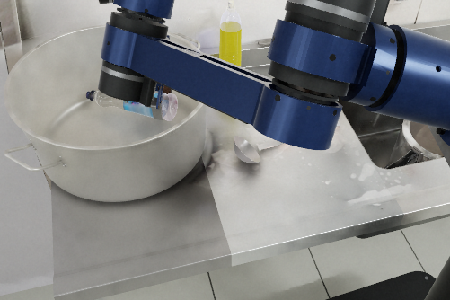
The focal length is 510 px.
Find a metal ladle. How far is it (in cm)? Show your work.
Position in the image: (247, 152)
Opposite edges: (233, 140), (255, 162)
Size in the image = √((255 - 233)² + (162 - 140)²) = 31 px
Actual size ≈ 7.5 cm
Depth = focal length × actual size / size in the image = 510 × 7.5 / 31 = 123.4 cm
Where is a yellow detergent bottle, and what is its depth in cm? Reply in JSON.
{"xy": [233, 35], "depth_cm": 126.1}
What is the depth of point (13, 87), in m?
1.06
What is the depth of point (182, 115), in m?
1.29
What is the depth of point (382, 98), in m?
0.53
